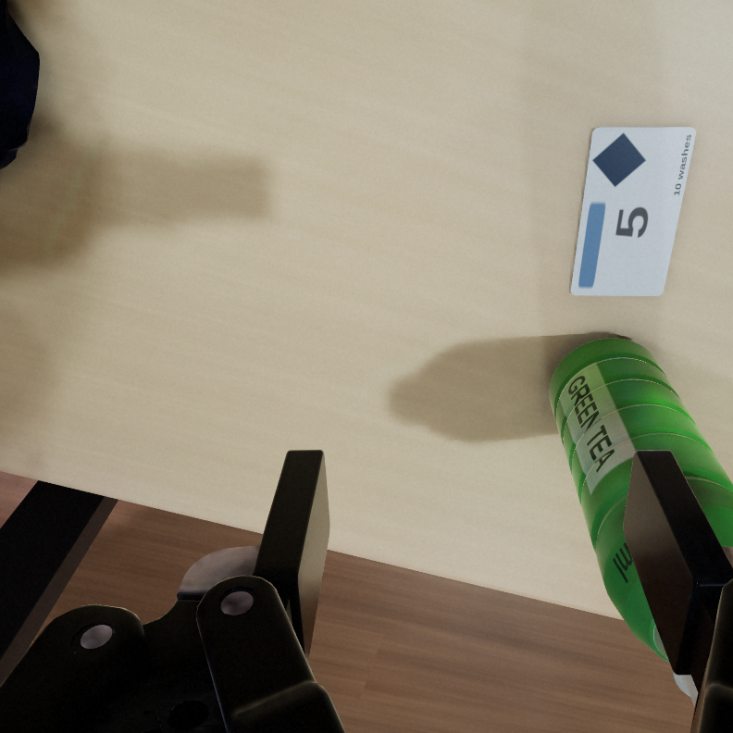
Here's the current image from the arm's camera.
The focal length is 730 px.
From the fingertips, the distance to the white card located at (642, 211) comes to 25 cm.
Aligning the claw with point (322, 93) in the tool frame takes 6 cm to the left and 5 cm up.
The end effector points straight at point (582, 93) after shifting 6 cm to the right and 5 cm up.
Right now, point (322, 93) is 24 cm from the gripper tips.
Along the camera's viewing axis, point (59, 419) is 42 cm out.
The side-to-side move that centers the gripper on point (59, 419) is 22 cm to the left.
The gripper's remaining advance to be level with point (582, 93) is 23 cm.
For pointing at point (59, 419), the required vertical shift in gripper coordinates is down.
